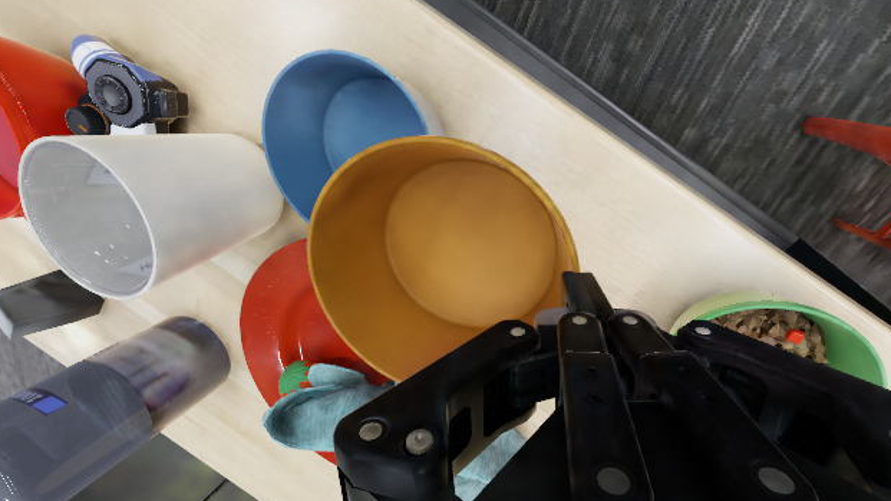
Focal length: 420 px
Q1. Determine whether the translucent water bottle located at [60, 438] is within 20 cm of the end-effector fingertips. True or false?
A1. False

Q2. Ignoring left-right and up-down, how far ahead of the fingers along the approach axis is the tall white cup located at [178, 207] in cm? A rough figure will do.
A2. 9

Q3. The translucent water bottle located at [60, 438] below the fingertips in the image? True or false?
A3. True

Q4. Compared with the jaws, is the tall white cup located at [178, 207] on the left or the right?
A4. left

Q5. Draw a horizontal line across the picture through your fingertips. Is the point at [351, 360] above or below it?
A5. Below

